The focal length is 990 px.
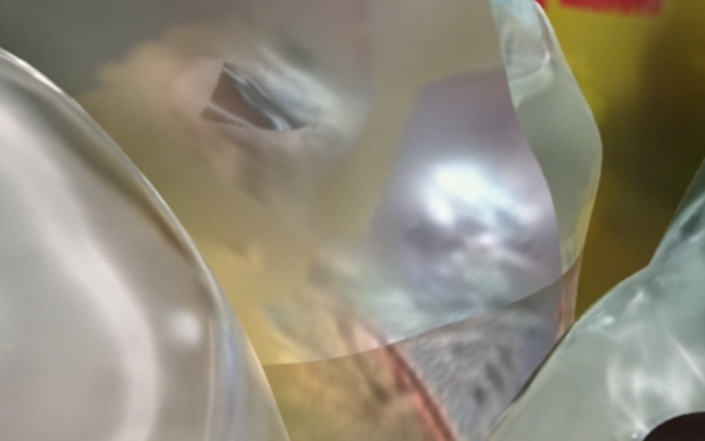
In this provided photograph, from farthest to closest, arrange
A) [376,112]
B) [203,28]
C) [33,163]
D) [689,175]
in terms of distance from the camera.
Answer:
1. [689,175]
2. [376,112]
3. [203,28]
4. [33,163]

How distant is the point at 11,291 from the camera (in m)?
0.174

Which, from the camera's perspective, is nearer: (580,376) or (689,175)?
(580,376)

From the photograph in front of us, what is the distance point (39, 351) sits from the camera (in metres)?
0.169

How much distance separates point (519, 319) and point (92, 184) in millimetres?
196

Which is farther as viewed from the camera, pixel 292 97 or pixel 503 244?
pixel 503 244

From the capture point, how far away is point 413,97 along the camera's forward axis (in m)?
0.291

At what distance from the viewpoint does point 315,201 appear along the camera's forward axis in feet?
0.927

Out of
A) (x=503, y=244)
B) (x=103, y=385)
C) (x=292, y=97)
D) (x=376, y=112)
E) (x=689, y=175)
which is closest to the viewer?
(x=103, y=385)

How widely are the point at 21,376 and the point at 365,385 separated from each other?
17.3 cm

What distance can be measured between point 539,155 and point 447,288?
0.180 feet

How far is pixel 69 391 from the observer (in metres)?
0.165

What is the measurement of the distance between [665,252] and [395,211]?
0.104m

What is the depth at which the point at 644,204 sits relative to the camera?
45.9cm

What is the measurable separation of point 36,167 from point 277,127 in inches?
3.29

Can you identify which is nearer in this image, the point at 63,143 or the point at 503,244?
the point at 63,143

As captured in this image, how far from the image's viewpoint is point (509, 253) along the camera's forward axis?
341 mm

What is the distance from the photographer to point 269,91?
0.258m

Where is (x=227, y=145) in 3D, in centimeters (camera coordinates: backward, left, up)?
(-26.0, 3.3, 2.0)

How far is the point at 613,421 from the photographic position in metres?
0.179

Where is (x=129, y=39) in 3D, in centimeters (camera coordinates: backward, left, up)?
(-23.3, 5.2, 4.2)

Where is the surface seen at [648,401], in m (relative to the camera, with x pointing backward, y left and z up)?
(-0.185, -0.055, -0.034)
